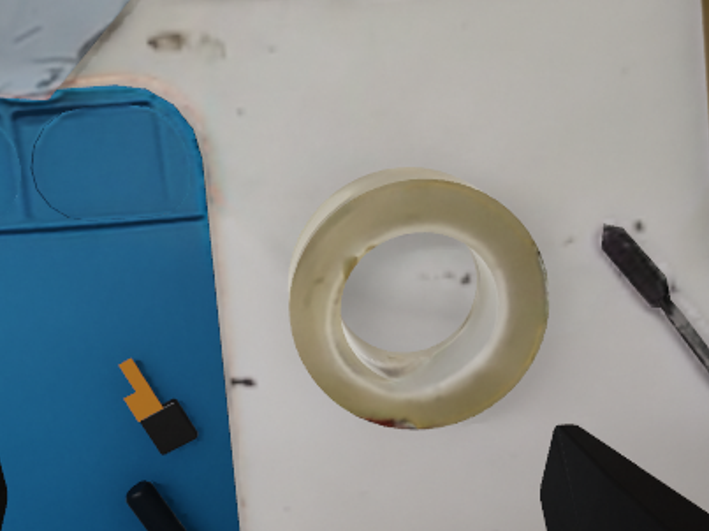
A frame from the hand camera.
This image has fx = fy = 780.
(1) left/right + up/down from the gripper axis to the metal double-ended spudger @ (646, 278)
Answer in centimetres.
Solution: Move 10 cm right and 3 cm down.
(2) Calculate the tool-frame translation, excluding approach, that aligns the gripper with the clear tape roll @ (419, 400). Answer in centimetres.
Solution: Move 4 cm right and 5 cm down.
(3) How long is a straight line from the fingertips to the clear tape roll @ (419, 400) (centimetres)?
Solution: approx 9 cm
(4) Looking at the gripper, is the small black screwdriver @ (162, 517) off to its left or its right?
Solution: Left, I think.
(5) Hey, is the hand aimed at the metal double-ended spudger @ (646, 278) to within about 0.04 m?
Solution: no
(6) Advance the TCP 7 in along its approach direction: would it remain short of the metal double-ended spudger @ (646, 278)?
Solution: no
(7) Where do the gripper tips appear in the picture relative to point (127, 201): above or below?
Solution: In the picture, the gripper tips are below point (127, 201).
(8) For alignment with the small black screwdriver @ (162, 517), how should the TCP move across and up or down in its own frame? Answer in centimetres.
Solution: It's 3 cm left and 9 cm down.
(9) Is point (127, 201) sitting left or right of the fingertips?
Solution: Left, judging by the image.
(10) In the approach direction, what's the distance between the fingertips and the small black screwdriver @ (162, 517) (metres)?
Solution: Approx. 0.07 m.
